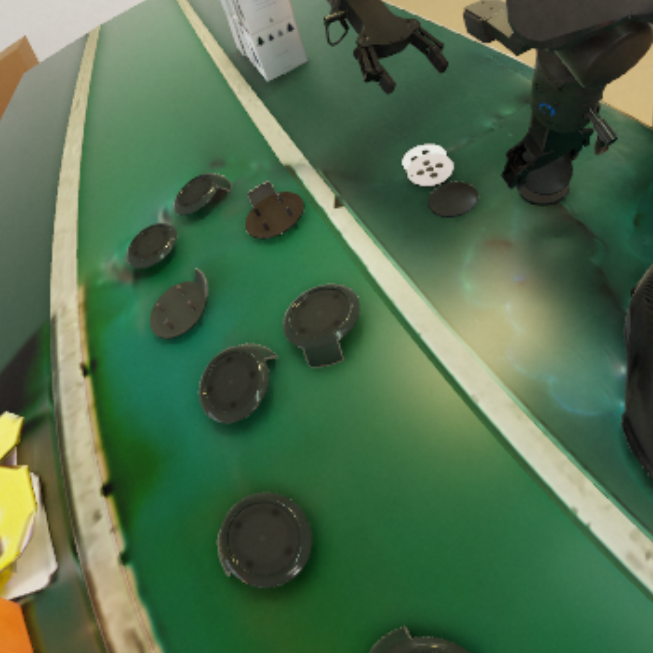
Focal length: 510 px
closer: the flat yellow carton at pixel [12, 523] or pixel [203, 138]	The flat yellow carton at pixel [12, 523].
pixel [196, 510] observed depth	19.2 in.
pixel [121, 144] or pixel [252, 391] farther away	Pixel [121, 144].
